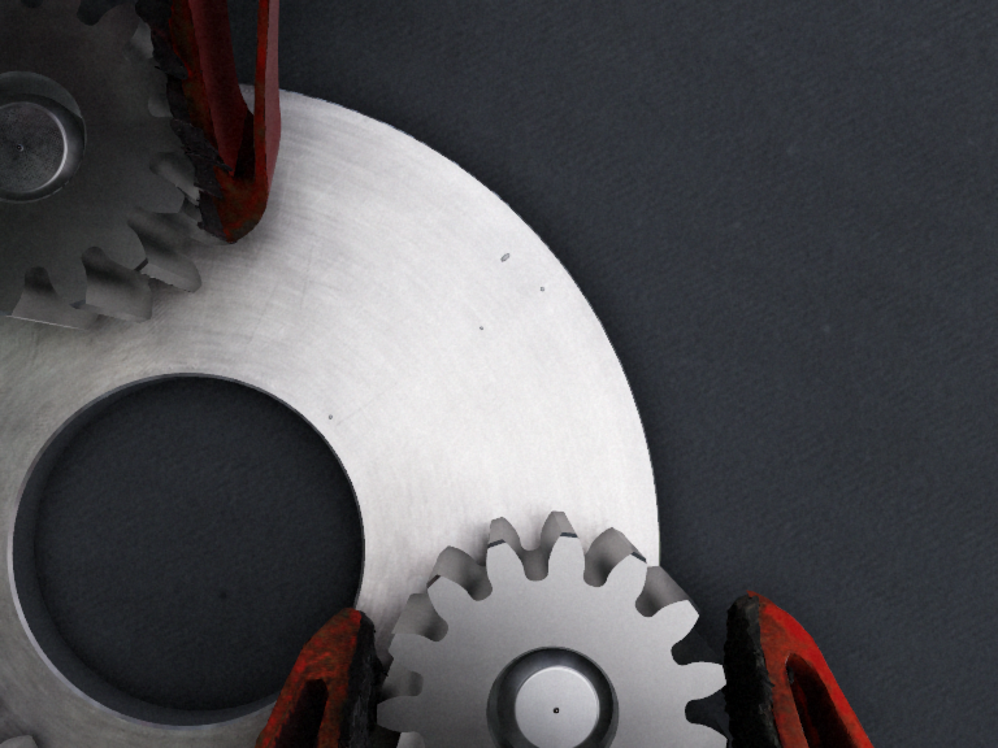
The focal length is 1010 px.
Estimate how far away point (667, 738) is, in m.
0.119
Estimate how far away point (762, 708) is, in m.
0.111
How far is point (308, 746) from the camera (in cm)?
12.4
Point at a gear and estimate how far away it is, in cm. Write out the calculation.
Pixel: (559, 600)
Endpoints: (394, 629), (695, 629)
Size in the image = 695 - 394 = 301 px
True size ≈ 3.6 cm
Depth = focal length * true size / size in the image = 1010 * 3.6 / 301 = 12.1 cm
